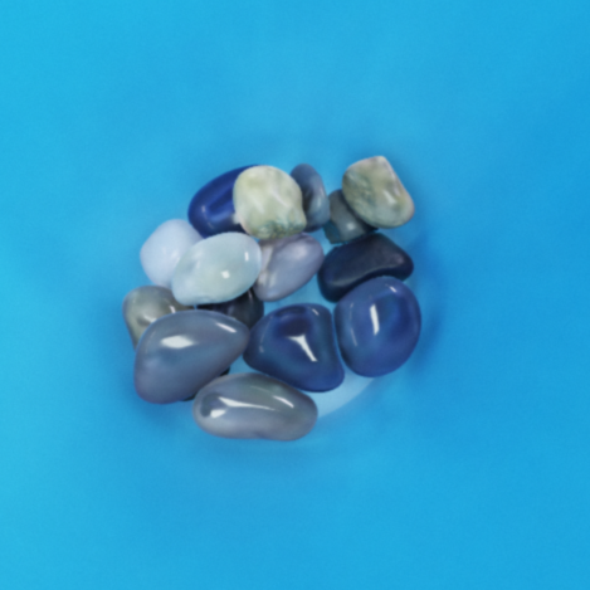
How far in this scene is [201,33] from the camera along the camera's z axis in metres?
0.100

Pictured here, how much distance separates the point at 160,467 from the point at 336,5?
0.602 feet

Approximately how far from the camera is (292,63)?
11.1 cm

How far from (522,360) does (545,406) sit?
15 millimetres

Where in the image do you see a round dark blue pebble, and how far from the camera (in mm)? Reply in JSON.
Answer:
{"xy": [370, 333], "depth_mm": 109}

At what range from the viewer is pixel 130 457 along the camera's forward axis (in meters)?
0.079

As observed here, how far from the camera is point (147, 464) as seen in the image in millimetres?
80

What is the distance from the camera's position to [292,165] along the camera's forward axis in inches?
6.21

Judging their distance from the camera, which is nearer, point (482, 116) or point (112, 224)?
point (482, 116)

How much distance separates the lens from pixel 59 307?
0.097 meters

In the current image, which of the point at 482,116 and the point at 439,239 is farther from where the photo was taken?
the point at 439,239

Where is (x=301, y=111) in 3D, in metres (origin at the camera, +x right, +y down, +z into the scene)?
(0.003, -0.099, 0.128)

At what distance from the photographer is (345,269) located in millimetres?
128

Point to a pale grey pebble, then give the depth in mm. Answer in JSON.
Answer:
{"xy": [240, 259], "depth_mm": 111}

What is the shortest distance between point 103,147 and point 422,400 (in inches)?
6.97

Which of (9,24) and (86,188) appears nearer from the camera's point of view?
(9,24)

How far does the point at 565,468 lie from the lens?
0.140ft

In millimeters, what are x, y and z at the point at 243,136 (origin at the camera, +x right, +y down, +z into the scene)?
(-30, -93, 140)

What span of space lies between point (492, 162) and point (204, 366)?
0.456 feet
